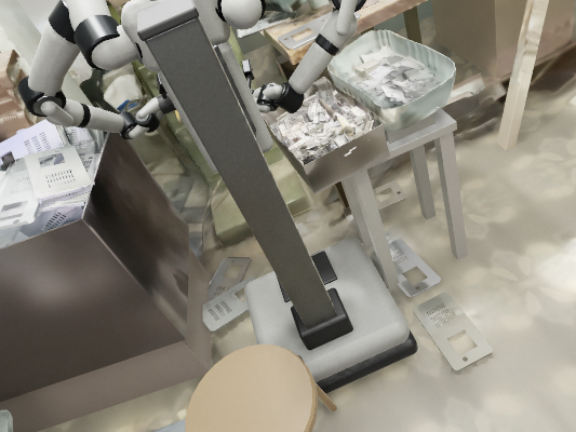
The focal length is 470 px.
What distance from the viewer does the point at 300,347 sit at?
1483mm

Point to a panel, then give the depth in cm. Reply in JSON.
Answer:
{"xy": [226, 298], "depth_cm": 193.9}

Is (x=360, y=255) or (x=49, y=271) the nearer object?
(x=49, y=271)

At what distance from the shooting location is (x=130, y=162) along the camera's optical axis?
64.76 inches

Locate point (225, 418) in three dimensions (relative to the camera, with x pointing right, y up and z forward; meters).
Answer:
(-0.146, -0.474, 1.114)

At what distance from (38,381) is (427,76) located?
1.59 m

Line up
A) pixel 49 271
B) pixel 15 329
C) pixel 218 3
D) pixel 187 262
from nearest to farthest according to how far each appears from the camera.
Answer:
1. pixel 218 3
2. pixel 49 271
3. pixel 15 329
4. pixel 187 262

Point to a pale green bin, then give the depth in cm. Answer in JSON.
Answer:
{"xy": [383, 42], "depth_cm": 155.1}

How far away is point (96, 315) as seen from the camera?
1.45 metres

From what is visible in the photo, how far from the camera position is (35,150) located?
1.54m

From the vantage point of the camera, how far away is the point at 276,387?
3.692 feet

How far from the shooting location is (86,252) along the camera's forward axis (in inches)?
50.55

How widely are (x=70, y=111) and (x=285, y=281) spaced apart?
0.70m

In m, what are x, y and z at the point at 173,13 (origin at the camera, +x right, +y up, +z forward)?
(-0.196, 0.347, 0.819)

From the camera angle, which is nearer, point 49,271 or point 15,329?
point 49,271

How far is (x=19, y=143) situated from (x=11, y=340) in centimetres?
61.5

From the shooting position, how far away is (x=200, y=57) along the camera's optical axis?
0.87 meters

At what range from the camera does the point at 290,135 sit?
147.4 cm

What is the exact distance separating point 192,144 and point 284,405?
1.43m
